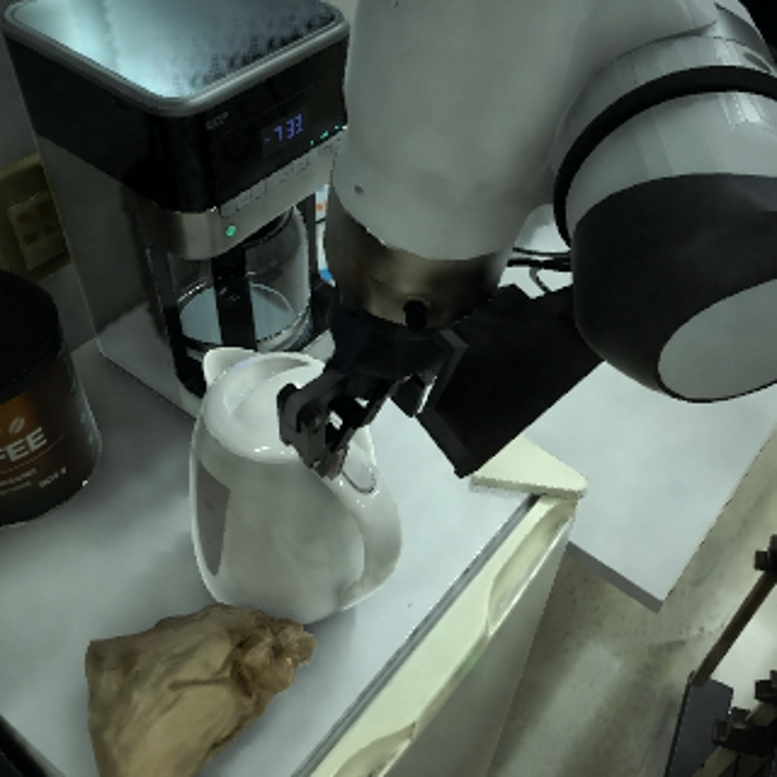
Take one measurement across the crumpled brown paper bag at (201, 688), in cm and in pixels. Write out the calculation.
Real size ≈ 11.2 cm
Edges: (180, 614), (219, 750)
Size in pixels = √((219 - 180)² + (750 - 614)²) = 141 px
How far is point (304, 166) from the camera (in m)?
0.728
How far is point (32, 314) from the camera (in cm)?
71.7
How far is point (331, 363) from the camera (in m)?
0.459
